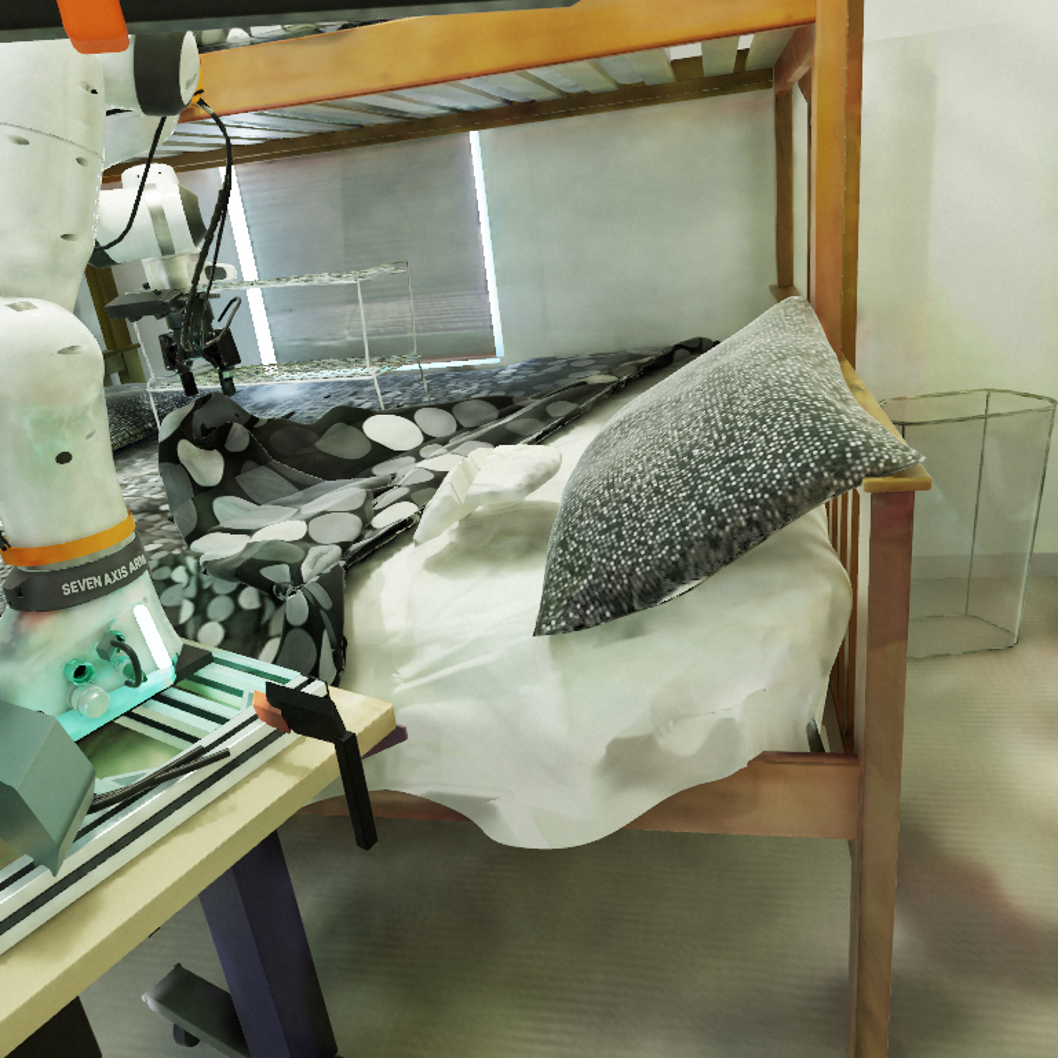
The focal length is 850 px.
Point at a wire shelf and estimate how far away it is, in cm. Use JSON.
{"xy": [323, 280], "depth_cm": 168.7}
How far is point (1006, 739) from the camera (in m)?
1.872
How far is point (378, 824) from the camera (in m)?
1.848
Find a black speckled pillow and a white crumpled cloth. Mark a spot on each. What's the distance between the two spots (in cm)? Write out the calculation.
Black speckled pillow: pixel (718, 455), depth ≈ 95.2 cm
White crumpled cloth: pixel (513, 475), depth ≈ 115.2 cm
Difference in the image plane ≈ 23.3 cm
Depth difference = 115.2 - 95.2 = 20.0 cm
Straight-line distance = √(difference in the image plane² + depth difference²) = √(23.3² + 20.0²) = 30.7 cm
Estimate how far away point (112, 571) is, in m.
0.839
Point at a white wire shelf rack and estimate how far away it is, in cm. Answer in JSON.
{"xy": [317, 362], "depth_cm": 196.6}
